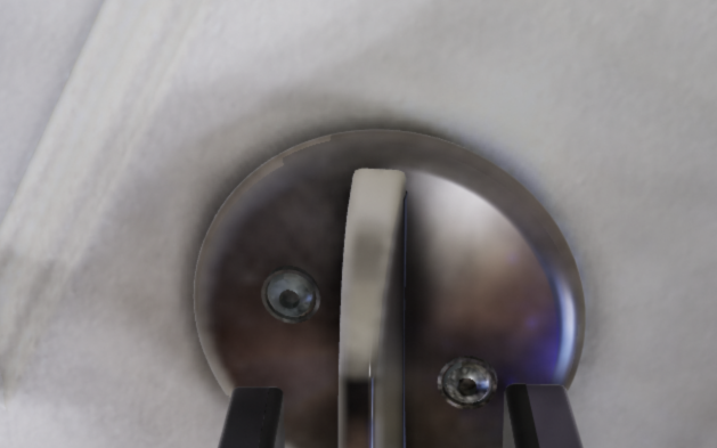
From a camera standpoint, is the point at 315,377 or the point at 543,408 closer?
the point at 543,408

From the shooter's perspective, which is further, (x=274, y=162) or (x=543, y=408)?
(x=274, y=162)

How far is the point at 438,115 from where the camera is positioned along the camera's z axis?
0.17m

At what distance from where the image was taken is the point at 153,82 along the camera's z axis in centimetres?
17.9

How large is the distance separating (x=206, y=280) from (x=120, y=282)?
0.02 meters

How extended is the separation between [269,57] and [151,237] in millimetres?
38

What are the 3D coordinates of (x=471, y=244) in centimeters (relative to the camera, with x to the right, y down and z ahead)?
(1.7, 0.3, 16.6)

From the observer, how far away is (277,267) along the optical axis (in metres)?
0.17

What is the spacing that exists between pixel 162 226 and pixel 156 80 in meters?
0.02

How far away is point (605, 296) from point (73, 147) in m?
0.09

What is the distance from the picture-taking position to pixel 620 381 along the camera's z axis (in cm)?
18.3

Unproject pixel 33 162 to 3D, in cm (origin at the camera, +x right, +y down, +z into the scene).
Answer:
(-5.6, -1.1, 19.6)

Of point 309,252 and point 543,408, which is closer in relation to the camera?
point 543,408

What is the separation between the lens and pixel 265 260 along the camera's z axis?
0.568 ft

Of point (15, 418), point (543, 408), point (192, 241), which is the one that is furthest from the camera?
point (15, 418)

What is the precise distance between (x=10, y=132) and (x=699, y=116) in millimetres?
113

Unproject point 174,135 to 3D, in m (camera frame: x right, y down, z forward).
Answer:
(-0.029, -0.014, 0.179)

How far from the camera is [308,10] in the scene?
0.17 metres

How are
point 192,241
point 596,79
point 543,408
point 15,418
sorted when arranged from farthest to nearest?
point 15,418
point 192,241
point 596,79
point 543,408

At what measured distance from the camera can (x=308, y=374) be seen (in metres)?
0.18

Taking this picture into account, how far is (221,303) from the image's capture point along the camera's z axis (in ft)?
0.58

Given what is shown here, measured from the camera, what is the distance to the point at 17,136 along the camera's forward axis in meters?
0.19

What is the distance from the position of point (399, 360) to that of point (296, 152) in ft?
0.11
